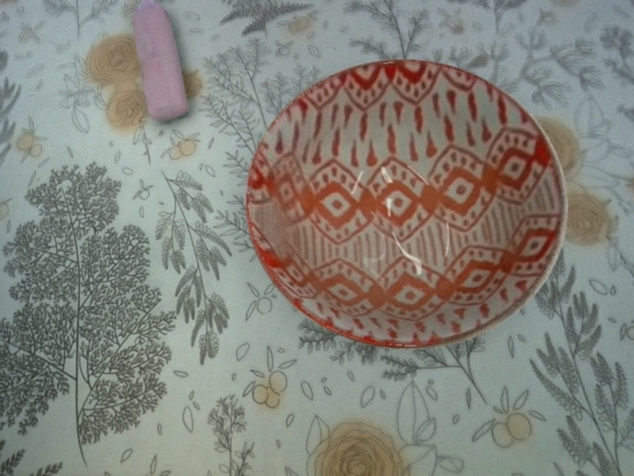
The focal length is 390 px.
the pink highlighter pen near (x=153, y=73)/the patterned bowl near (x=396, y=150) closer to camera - the patterned bowl
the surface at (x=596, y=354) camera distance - 6.9 inches
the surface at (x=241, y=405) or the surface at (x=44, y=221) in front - the surface at (x=241, y=405)
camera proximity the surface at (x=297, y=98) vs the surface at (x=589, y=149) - the surface at (x=297, y=98)
